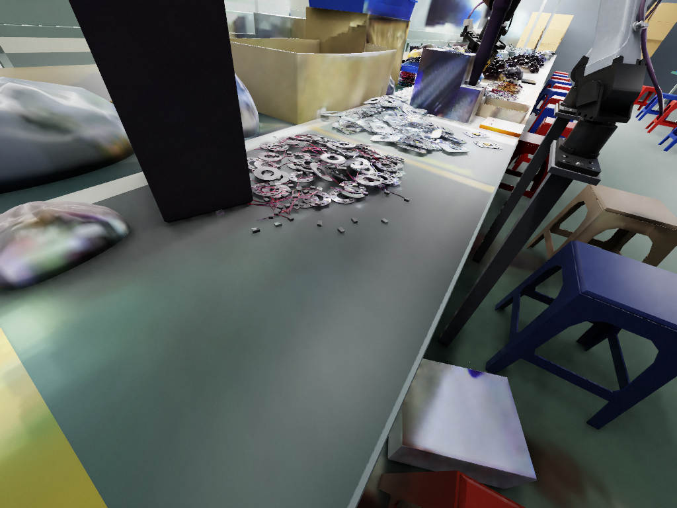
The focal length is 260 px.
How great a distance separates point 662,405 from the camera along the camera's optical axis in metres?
0.948

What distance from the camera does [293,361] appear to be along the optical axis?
0.191 m

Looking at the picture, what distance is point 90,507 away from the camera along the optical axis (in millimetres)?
128

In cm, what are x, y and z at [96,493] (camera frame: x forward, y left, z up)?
(13.2, 12.3, -12.1)

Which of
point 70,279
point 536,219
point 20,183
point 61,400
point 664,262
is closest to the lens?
point 61,400

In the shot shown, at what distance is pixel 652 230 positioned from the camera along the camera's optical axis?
1047mm

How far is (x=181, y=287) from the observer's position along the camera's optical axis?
0.231 meters

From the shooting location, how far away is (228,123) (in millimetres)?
265

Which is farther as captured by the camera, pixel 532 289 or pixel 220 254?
pixel 532 289

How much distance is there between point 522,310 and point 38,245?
5.005 ft

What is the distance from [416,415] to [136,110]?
831 millimetres

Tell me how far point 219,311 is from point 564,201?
275.7cm

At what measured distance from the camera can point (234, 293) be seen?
23.1 cm

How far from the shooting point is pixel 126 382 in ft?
0.560

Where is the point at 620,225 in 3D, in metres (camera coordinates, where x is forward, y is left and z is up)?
(1.082, -1.173, 0.120)

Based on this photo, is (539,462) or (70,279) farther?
(539,462)

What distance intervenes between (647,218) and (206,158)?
157.7cm
